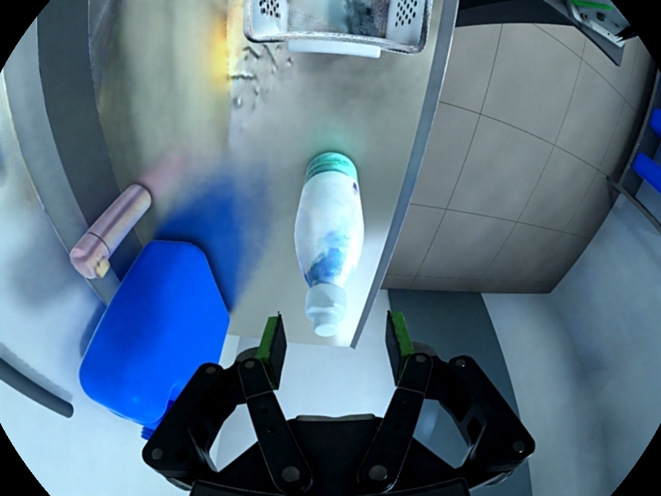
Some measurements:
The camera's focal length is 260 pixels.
**Question:** offset fingertips→the pink thermos at 124,217, gripper frame, all three axes
I need it in inches. Positive means right and up and forward.
**Answer:** (-14.1, +1.0, +8.1)

**Question:** Tell me how to nudge the arm so it's aiming right at the white bottle at 339,206. I need it in inches. Count right and up as positive.
**Answer:** (+0.2, +1.8)

**Question:** Should you shift left or right to be lined up with the blue container at 126,376?
**Answer:** left

